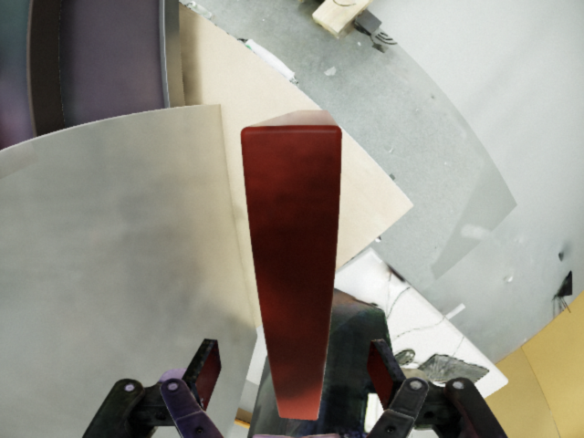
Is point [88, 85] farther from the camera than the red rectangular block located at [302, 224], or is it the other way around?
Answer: Point [88, 85].
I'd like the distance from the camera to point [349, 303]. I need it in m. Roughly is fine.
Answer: 0.60 m.
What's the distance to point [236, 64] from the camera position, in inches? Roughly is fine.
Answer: 12 in.
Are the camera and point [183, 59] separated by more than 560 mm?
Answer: No.
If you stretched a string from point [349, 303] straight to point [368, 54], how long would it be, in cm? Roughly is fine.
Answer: 104 cm.
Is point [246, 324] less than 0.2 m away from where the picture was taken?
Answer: No.
